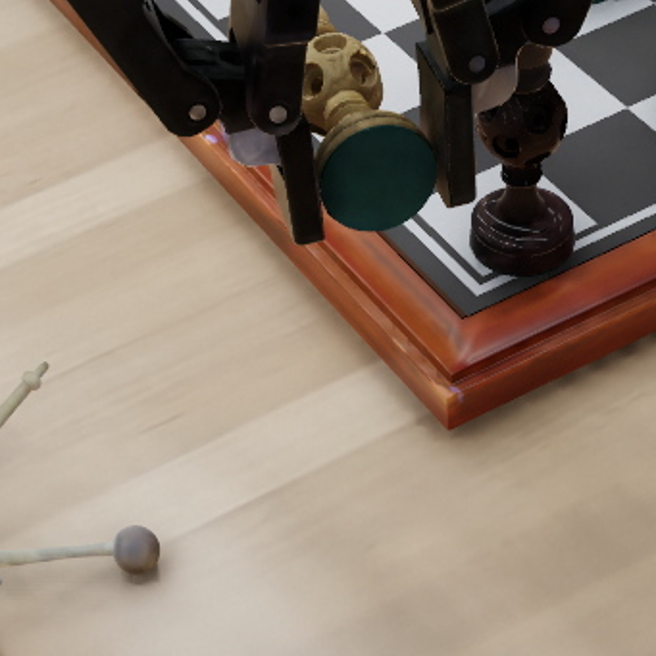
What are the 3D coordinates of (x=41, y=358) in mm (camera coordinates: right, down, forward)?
(-86, 9, 691)

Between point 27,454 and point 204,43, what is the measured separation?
0.174 metres

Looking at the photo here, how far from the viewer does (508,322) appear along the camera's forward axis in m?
0.660

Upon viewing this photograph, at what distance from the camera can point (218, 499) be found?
644 mm

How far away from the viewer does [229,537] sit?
63.3cm

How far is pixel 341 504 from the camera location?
2.096ft

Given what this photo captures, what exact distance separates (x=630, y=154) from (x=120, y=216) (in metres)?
0.161

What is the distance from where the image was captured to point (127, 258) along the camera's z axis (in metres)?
0.722

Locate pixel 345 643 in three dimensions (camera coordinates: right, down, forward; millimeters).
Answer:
(5, 82, 603)

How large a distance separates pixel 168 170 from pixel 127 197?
0.018m

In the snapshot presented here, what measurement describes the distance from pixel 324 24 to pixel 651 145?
0.149 metres

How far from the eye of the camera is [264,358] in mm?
684

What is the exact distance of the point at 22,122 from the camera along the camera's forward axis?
77.7 centimetres

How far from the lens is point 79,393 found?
2.228 ft

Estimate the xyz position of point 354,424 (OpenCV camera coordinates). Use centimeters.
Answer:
(0.8, 2.7, 66.2)

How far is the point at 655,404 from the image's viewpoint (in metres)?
0.659
